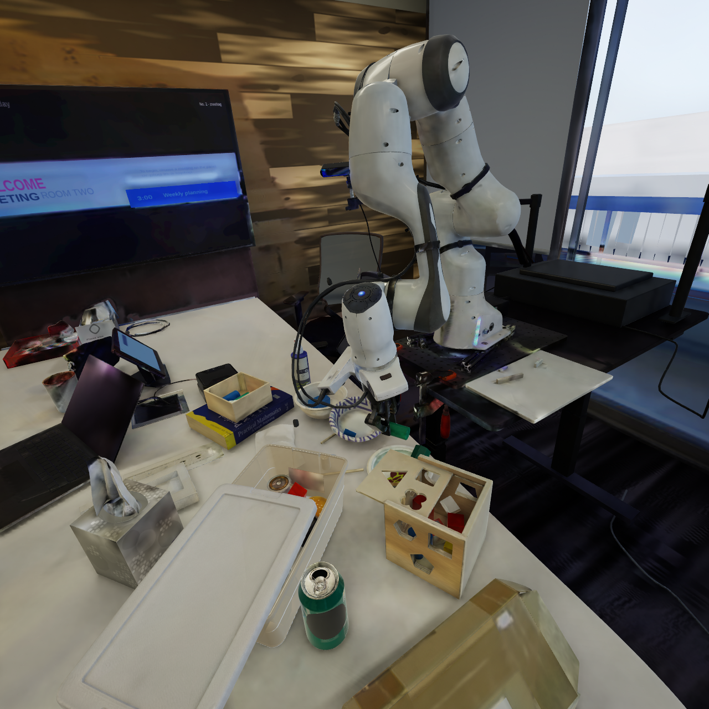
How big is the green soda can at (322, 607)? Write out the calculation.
Actual span ≈ 12.5 cm
Endpoints: (318, 562), (327, 649)
Apparent span = sqrt((327 - 318)^2 + (649 - 562)^2) = 87 px
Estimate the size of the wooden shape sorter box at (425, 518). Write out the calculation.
Actual span ≈ 23.8 cm
Endpoints: (356, 490), (482, 542)
Apparent span = sqrt((482 - 356)^2 + (542 - 490)^2) = 136 px
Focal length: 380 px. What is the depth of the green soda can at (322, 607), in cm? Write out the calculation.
Depth = focal length * actual span / apparent span = 380 * 12.5 / 87 = 54.6 cm
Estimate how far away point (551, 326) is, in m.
1.20
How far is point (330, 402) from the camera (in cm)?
114.0
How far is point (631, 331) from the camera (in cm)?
112.3
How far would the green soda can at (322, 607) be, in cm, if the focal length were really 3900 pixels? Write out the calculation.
Depth = focal length * actual span / apparent span = 3900 * 12.5 / 87 = 560.3 cm
